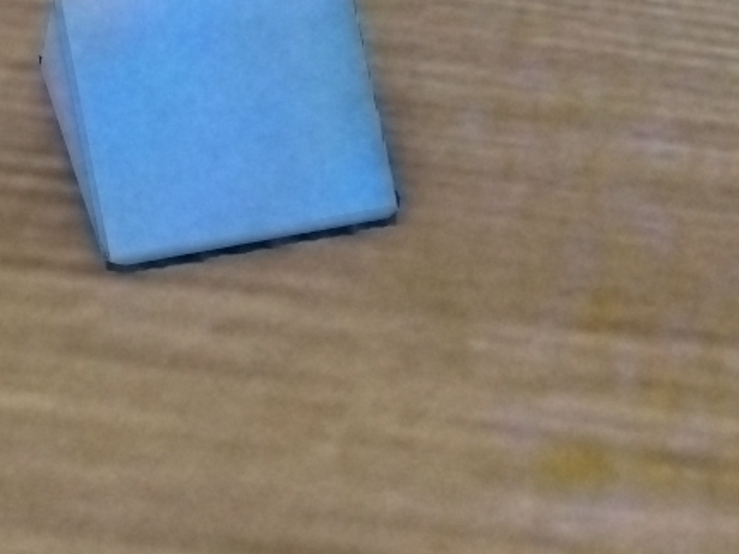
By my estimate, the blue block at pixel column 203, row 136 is 171 mm from the camera.
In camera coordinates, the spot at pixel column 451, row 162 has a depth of 185 mm.
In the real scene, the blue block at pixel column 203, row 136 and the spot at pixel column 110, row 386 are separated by 29 mm, point to point.
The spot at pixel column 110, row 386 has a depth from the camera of 156 mm.
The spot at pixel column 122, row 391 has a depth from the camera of 155 mm.
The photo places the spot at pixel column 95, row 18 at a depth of 170 mm.
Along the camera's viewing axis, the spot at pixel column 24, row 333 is 161 mm out.
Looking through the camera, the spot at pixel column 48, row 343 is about 160 mm away.
